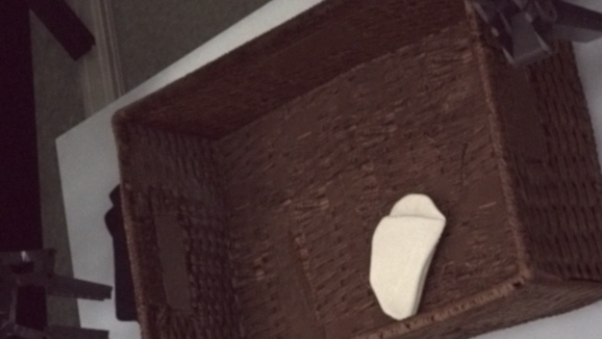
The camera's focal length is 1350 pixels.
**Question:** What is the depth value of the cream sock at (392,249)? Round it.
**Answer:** 108 cm.

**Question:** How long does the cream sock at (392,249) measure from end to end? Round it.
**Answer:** 10 cm.

